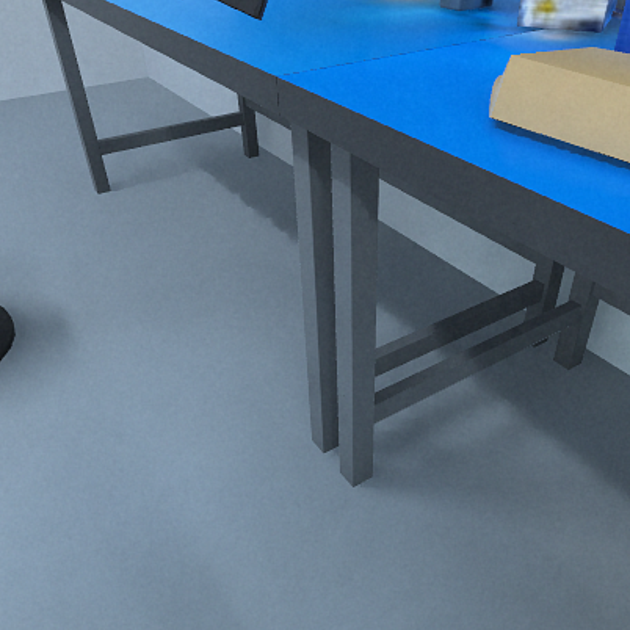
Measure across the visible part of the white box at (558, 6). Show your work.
Physical size ≈ 16.6 cm
Edges: (520, 6), (615, 6)
Size in the image = 615 − 520 = 95 px
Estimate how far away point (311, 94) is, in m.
0.75
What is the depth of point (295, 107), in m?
0.79
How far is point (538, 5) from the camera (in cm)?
100.9
